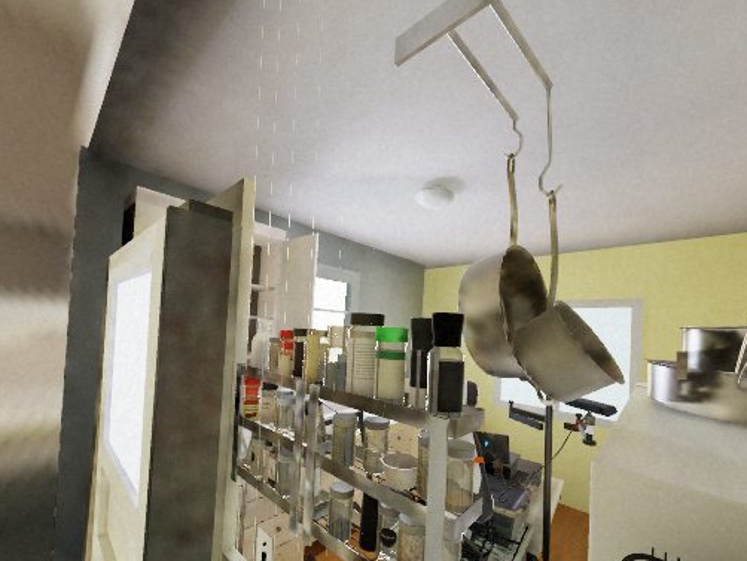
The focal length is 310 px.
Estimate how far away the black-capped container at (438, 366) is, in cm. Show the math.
Real span ≈ 13.3 cm
Opposite edges: (444, 414), (448, 312)
Span in pixels = sqrt((448 - 444)^2 + (414 - 312)^2) = 102 px
Depth = focal length * real span / span in pixels = 310 * 13.3 / 102 = 40.4 cm
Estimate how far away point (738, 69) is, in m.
1.070
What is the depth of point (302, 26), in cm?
99.1
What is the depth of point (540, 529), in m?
1.501
